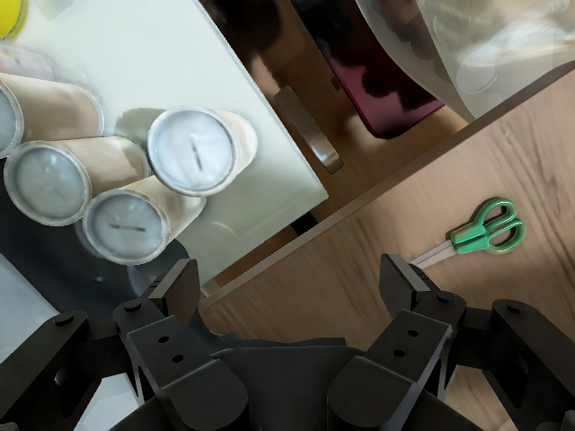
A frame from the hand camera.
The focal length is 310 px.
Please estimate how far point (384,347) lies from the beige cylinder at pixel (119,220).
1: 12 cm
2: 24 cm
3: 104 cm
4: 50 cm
2

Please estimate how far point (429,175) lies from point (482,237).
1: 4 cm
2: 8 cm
2

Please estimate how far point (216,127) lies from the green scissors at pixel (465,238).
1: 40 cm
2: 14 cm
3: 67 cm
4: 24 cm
4

